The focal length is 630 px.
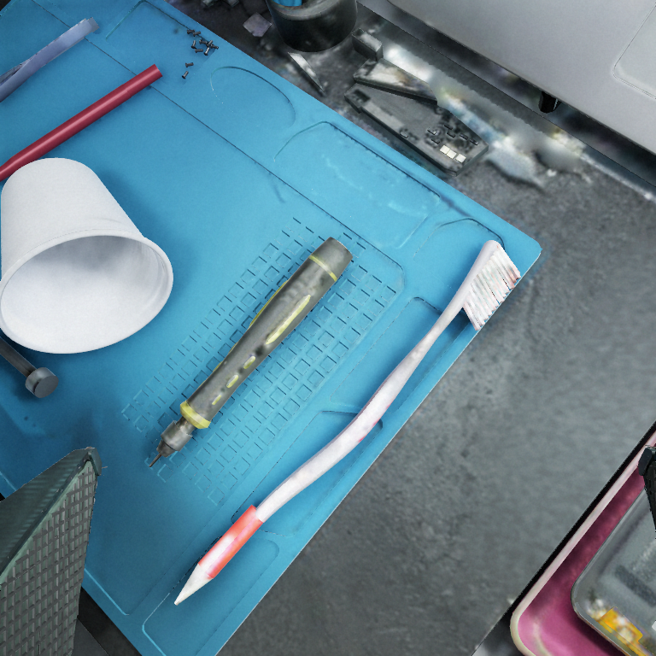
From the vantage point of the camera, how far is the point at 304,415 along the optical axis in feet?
0.871

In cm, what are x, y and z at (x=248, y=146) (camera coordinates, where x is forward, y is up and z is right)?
(30.7, 8.8, -3.9)

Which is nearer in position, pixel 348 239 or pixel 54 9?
pixel 348 239

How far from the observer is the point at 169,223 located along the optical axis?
0.305m

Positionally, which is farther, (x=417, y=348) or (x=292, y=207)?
(x=292, y=207)

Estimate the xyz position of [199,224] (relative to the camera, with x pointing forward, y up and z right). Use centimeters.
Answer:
(30.2, 4.9, -6.1)

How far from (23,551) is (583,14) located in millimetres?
274

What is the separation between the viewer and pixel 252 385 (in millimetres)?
275

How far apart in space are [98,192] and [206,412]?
0.104 metres

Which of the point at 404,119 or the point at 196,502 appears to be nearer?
the point at 196,502

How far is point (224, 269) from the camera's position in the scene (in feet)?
0.961

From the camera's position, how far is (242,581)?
25.3cm

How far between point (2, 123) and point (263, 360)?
0.202 meters

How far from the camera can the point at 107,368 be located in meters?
0.290

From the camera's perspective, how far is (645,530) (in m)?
0.235

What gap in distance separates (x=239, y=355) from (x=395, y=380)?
0.065m

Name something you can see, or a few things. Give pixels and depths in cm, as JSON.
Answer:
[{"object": "toothbrush", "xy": [486, 284], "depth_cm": 25.6}, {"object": "yellow black screwdriver", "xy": [293, 306], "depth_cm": 26.5}, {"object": "plastic cup", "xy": [67, 272], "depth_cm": 29.9}, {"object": "dark red rod", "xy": [28, 153], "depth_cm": 32.2}]

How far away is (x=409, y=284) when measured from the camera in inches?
10.75
